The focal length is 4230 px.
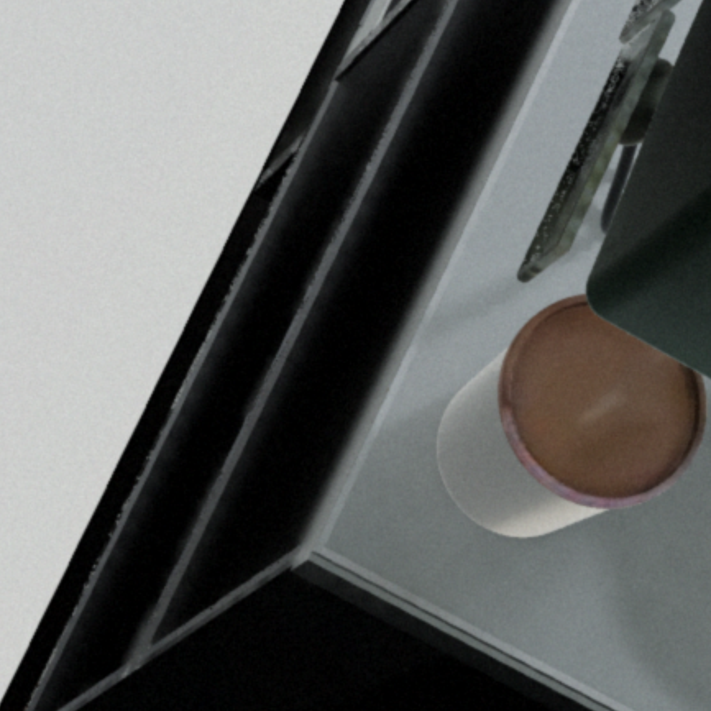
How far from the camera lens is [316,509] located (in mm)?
2207

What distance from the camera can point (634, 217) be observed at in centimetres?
183.6

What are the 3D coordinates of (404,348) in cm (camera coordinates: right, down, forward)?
(2.5, -0.3, 217.6)

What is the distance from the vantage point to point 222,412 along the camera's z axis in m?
2.724

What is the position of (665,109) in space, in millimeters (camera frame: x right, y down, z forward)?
(137, -109, 1874)

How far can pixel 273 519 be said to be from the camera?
232.0 cm

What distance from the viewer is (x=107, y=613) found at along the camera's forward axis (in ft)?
9.039

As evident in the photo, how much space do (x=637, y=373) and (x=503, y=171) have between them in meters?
0.194

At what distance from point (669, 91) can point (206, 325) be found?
1244 mm

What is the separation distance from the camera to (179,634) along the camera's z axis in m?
2.425

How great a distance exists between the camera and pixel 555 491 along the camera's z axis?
79.88 inches

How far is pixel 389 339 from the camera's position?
2261 millimetres

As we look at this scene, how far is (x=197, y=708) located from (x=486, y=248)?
43.7 centimetres

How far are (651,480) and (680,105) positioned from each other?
0.258 metres

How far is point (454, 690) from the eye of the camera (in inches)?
88.35

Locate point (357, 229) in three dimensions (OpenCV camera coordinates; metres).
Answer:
(0.001, -0.077, 2.577)

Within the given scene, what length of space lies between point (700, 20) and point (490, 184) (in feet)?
1.072
